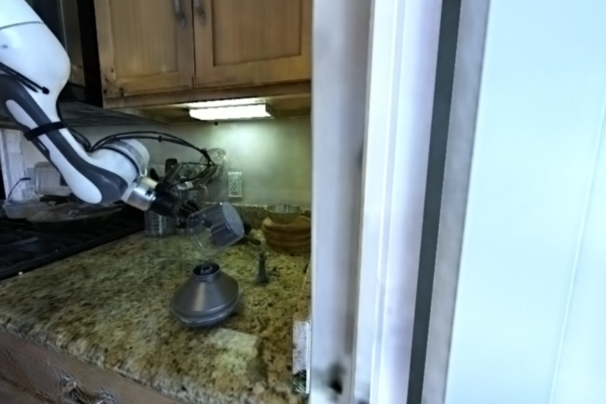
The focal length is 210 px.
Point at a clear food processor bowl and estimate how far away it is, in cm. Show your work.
Location: (207, 226)
Edge pixels: (191, 241), (239, 216)
Apparent span = √((239 − 191)² + (241 − 216)²) = 54 px
Actual span ≈ 14.7 cm
Depth = focal length × actual span ÷ apparent span = 210 × 14.7 ÷ 54 = 57.2 cm
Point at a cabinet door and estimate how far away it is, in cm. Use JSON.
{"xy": [136, 53], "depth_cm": 66.1}
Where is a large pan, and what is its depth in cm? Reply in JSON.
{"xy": [69, 229], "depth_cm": 73.2}
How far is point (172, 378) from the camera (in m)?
0.30
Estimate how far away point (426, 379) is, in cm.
22.6
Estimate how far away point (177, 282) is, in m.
0.52
